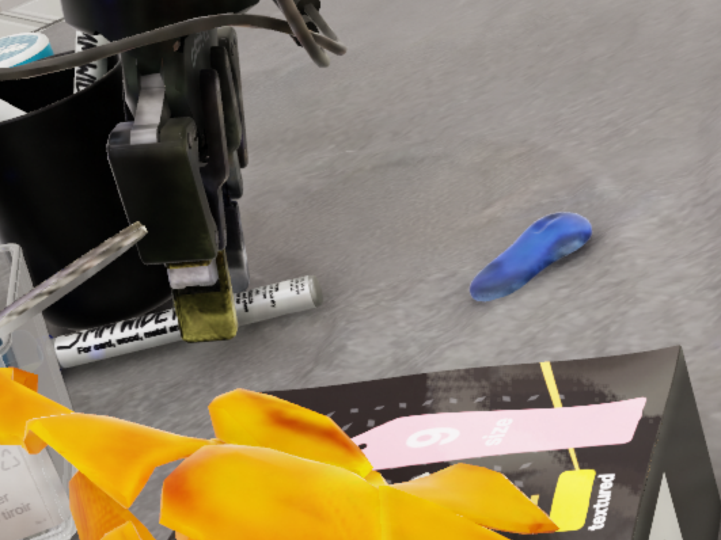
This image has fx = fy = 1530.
- How far is the spot at pixel 545,531 from the spot at pixel 365,421?
1. 166 millimetres
2. 252 millimetres
3. 109 millimetres
4. 381 millimetres
- 3
- How far away does the spot at pixel 365,421 sit from the point where this was shot?
1. 425 millimetres
2. 784 millimetres
- 1
- From the viewpoint of this shot, is the spot at pixel 230,504 under 600 millimetres away?
1. No
2. Yes
- 2
